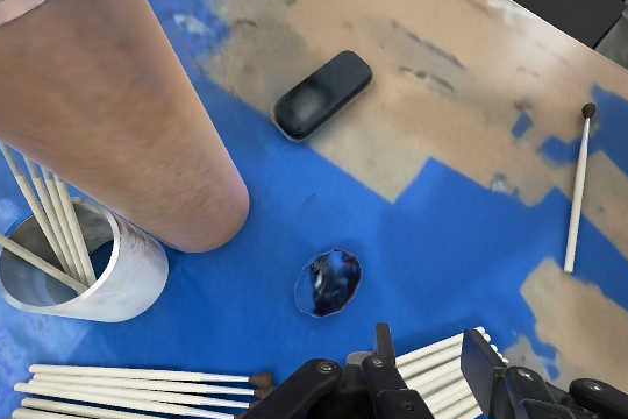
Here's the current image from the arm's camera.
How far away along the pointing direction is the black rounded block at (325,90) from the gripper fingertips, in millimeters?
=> Roughly 207 mm.
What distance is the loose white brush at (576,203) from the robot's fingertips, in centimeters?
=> 26.3 cm.
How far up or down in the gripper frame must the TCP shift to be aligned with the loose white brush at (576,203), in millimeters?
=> Move the gripper 63 mm up.
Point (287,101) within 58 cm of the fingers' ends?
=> yep
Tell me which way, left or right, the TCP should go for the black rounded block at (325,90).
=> Left, no doubt.
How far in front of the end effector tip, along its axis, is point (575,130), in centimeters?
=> 23.4 cm from the fingertips.
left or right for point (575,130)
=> Looks like right.
